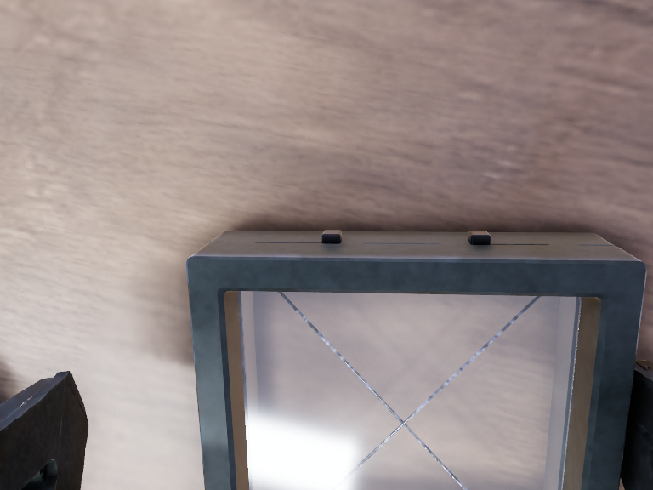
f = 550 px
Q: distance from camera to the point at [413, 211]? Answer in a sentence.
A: It's about 10.3 cm away.
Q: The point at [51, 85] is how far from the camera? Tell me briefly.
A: Roughly 10.4 cm from the viewpoint.
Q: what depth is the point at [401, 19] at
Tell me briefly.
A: Depth: 9.5 cm.
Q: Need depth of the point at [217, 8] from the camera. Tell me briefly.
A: 9.8 cm.
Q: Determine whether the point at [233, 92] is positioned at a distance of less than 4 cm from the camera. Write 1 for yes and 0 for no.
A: 0
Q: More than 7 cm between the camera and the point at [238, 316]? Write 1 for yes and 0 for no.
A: 1
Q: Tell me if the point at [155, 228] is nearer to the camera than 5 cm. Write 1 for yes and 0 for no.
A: 0
